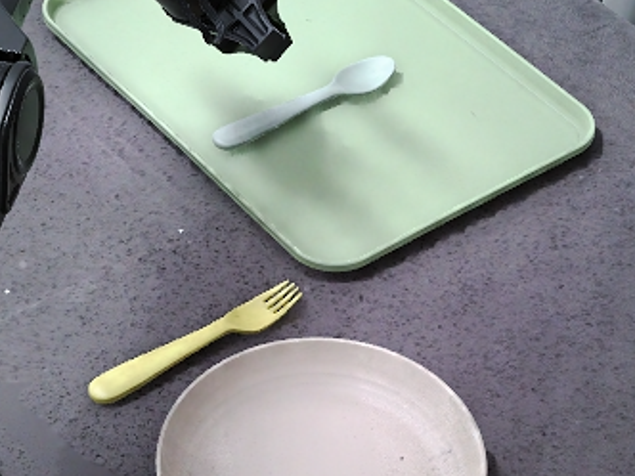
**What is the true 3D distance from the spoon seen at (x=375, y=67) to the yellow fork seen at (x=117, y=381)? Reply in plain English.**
The actual distance between the spoon seen at (x=375, y=67) and the yellow fork seen at (x=117, y=381) is close to 0.36 m.

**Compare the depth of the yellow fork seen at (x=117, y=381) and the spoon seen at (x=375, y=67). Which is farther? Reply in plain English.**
In terms of distance to the camera, between the yellow fork seen at (x=117, y=381) and the spoon seen at (x=375, y=67) the larger belongs to the spoon.

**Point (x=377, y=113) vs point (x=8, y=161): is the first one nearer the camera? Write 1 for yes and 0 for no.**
0

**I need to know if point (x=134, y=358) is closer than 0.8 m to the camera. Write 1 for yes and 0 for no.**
0

